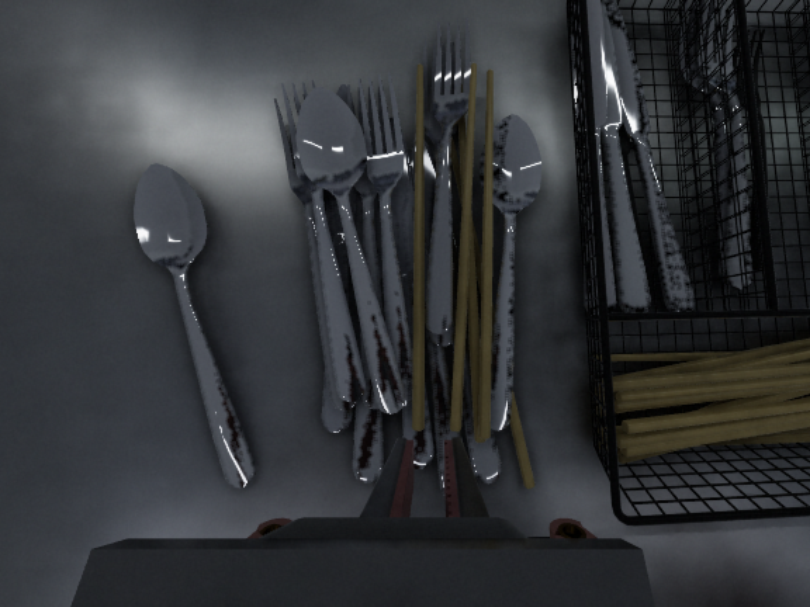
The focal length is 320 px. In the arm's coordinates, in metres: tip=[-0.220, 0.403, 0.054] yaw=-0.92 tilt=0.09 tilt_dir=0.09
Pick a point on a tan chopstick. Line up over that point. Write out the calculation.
Tan chopstick: pixel (418, 391)
Spot straight below the gripper: (427, 427)
Offset right in the image ≈ -0.006 m
Offset up in the image ≈ 0.022 m
Image right, in the arm's axes = (cos(yaw), sin(yaw)) = (cos(-0.92), sin(-0.92)) = (0.606, -0.796)
Image up, in the arm's axes = (-sin(yaw), cos(yaw)) = (0.796, 0.606)
Move = offset right × image right + offset up × image up = -0.006 × (0.606, -0.796) + 0.022 × (0.796, 0.606) = (0.014, 0.018) m
Target = tip + move = (-0.220, 0.403) + (0.014, 0.018) = (-0.206, 0.421) m
Length of the move = √(0.014² + 0.018²) = 0.023 m
Lined up before the move (within 0.02 m)? 0.023 ≥ 0.02, so no
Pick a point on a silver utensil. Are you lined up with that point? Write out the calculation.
Silver utensil: pixel (364, 423)
Spot straight below the gripper: (427, 427)
Offset right in the image ≈ -0.036 m
Offset up in the image ≈ 0.002 m
Image right, in the arm's axes = (cos(yaw), sin(yaw)) = (cos(-0.92), sin(-0.92)) = (0.606, -0.796)
Image up, in the arm's axes = (-sin(yaw), cos(yaw)) = (0.796, 0.606)
Move = offset right × image right + offset up × image up = -0.036 × (0.606, -0.796) + 0.002 × (0.796, 0.606) = (-0.020, 0.030) m
Target = tip + move = (-0.220, 0.403) + (-0.020, 0.030) = (-0.240, 0.433) m
Length of the move = √((-0.020)² + 0.030²) = 0.036 m
Lined up (within 0.02 m)? 0.036 ≥ 0.02, so no
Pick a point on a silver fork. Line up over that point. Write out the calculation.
Silver fork: pixel (443, 107)
Spot straight below the gripper: (427, 427)
Offset right in the image ≈ 0.010 m
Offset up in the image ≈ 0.195 m
Image right, in the arm's axes = (cos(yaw), sin(yaw)) = (cos(-0.92), sin(-0.92)) = (0.606, -0.796)
Image up, in the arm's axes = (-sin(yaw), cos(yaw)) = (0.796, 0.606)
Move = offset right × image right + offset up × image up = 0.010 × (0.606, -0.796) + 0.195 × (0.796, 0.606) = (0.161, 0.110) m
Target = tip + move = (-0.220, 0.403) + (0.161, 0.110) = (-0.059, 0.513) m
Length of the move = √(0.161² + 0.110²) = 0.195 m
Lined up before the move (within 0.02 m)? 0.195 ≥ 0.02, so no
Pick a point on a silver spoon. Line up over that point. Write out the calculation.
Silver spoon: pixel (172, 247)
Spot straight below the gripper: (427, 427)
Offset right in the image ≈ -0.152 m
Offset up in the image ≈ 0.106 m
Image right, in the arm's axes = (cos(yaw), sin(yaw)) = (cos(-0.92), sin(-0.92)) = (0.606, -0.796)
Image up, in the arm's axes = (-sin(yaw), cos(yaw)) = (0.796, 0.606)
Move = offset right × image right + offset up × image up = -0.152 × (0.606, -0.796) + 0.106 × (0.796, 0.606) = (-0.008, 0.185) m
Target = tip + move = (-0.220, 0.403) + (-0.008, 0.185) = (-0.228, 0.588) m
Length of the move = √((-0.008)² + 0.185²) = 0.185 m
Lined up before the move (within 0.02 m)? 0.185 ≥ 0.02, so no
